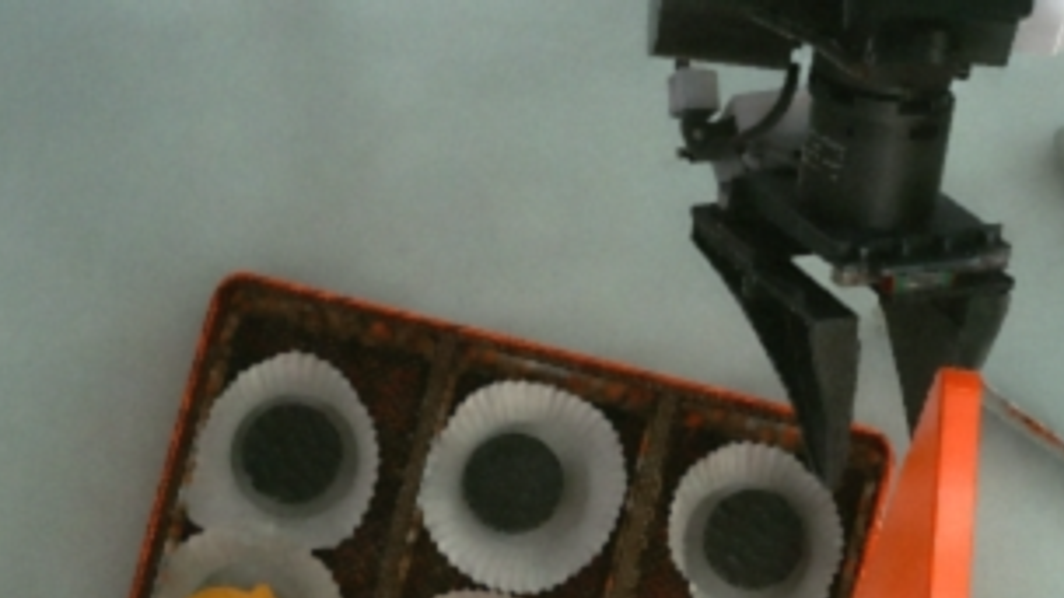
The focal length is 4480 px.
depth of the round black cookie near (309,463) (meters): 2.05
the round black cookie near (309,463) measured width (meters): 0.05
